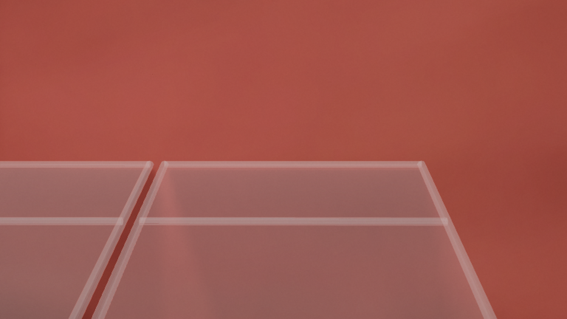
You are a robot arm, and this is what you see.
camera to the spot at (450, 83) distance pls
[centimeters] 18.0
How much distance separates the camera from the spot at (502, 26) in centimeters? 18.3
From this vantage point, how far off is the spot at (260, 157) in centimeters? 17.5
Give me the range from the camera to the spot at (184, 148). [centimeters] 17.6
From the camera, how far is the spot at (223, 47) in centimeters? 18.3
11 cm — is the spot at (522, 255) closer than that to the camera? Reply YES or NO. NO
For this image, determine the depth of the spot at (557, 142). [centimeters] 17.5
